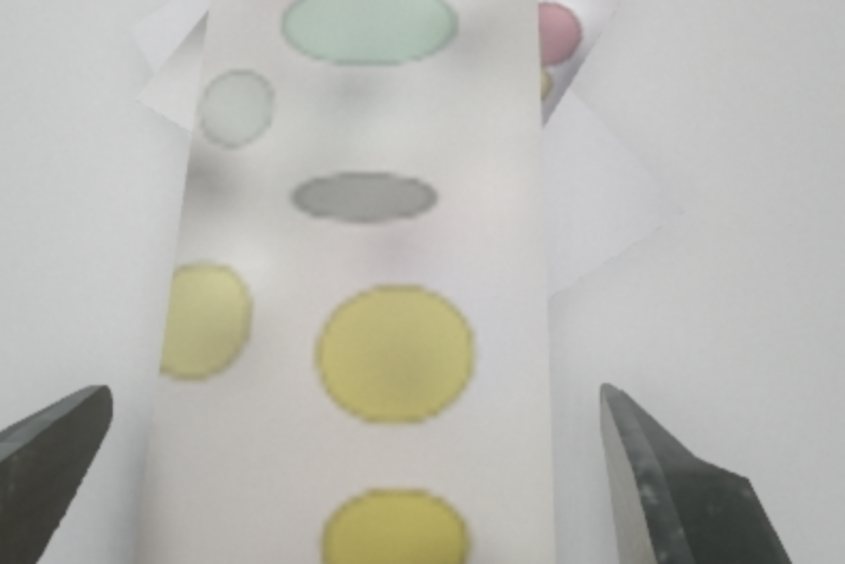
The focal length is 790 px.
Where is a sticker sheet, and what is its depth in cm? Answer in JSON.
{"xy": [311, 458], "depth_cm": 14.0}
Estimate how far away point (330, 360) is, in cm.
14.6
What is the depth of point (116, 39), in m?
0.178
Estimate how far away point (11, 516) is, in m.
0.104
